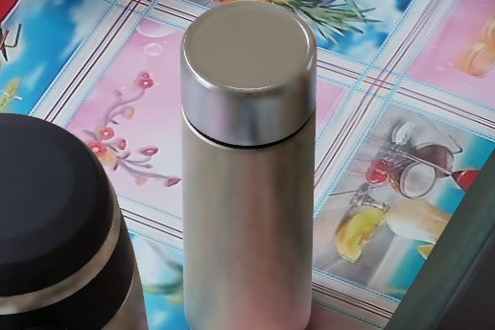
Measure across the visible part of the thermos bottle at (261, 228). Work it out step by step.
Actual size ≈ 6.6 cm
Endpoints: (182, 227), (312, 229)
Apparent size = sqrt((312 - 182)^2 + (229 - 227)^2) = 130 px
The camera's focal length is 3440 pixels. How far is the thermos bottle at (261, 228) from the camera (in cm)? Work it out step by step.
Distance = focal length * actual size / apparent size = 3440 * 6.6 / 130 = 174.6 cm
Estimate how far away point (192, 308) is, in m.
1.787
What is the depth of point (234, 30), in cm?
166.8
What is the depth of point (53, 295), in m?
1.442
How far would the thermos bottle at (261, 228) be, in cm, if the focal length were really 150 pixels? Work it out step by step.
Distance = focal length * actual size / apparent size = 150 * 6.6 / 130 = 7.6 cm
